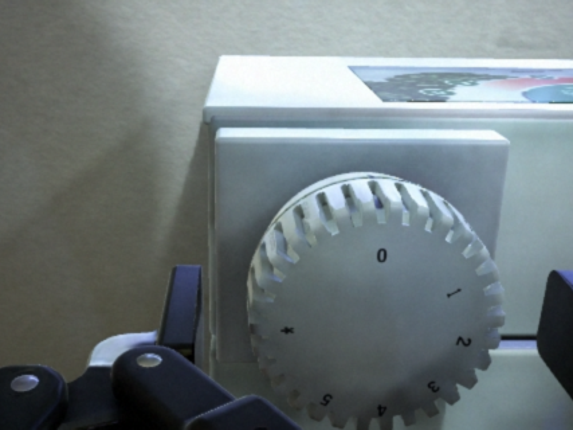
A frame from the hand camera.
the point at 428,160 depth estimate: 184 mm.
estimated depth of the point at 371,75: 247 mm.
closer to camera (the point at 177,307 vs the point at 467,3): The point at 177,307.
